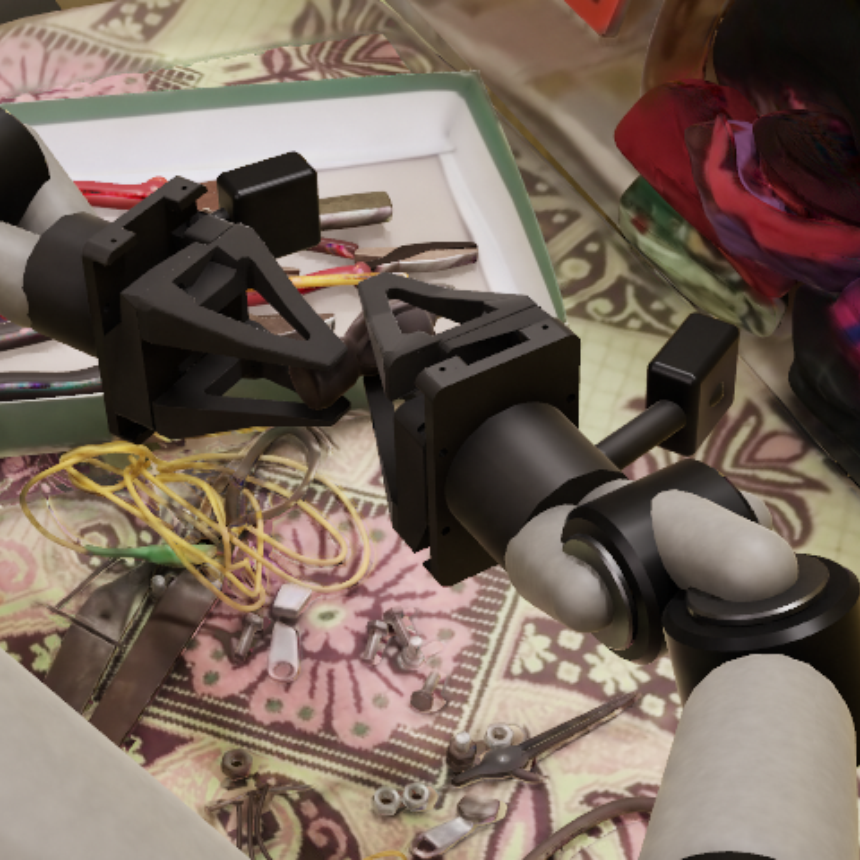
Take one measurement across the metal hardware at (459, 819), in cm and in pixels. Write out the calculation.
Real span ≈ 4.5 cm
Opposite edges: (412, 848), (494, 799)
Span in the image = sqrt((494 - 412)^2 + (848 - 799)^2) = 96 px
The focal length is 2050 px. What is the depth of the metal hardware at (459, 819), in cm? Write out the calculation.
Distance from the camera = focal length * real span / span in the image = 2050 * 4.5 / 96 = 96.1 cm
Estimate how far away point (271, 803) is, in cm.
95.4
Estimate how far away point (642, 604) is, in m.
0.67
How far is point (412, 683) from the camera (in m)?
1.01
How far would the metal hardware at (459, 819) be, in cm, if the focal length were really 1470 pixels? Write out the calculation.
Distance from the camera = focal length * real span / span in the image = 1470 * 4.5 / 96 = 68.9 cm
